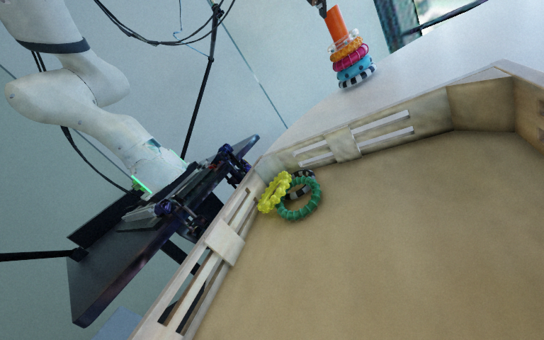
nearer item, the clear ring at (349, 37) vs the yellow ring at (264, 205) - the yellow ring
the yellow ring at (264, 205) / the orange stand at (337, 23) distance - 50 centimeters
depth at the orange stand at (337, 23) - 46 centimeters
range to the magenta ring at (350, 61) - 47 centimeters
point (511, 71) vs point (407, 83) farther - point (407, 83)
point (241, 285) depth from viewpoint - 18 centimeters
